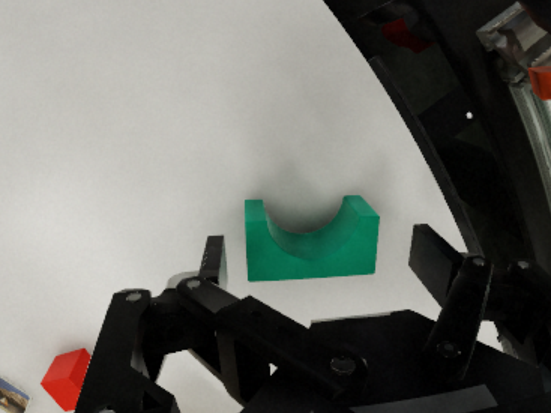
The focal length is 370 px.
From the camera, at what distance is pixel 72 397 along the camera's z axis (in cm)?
18.6

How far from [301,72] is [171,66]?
2.38 inches

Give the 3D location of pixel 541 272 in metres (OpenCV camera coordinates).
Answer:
(0.096, 0.022, 0.106)

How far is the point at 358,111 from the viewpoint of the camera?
6.80 inches

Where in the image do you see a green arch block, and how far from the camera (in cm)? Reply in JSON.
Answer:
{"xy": [358, 233], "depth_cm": 15.9}

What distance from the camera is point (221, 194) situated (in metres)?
0.181

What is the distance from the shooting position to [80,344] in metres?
0.208

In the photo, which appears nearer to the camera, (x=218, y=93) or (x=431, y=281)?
(x=431, y=281)

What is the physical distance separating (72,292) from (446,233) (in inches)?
8.89

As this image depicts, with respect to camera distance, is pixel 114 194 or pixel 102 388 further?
pixel 114 194

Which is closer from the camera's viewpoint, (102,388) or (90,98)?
(102,388)

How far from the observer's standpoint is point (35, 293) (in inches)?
7.60

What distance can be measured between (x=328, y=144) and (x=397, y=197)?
0.157 ft

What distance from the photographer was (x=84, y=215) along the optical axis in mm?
179

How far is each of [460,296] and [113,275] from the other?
17.6cm

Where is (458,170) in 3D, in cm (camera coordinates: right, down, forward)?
(26.9, -5.4, 49.2)

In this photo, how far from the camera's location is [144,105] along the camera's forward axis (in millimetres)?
163

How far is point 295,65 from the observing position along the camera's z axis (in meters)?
0.163
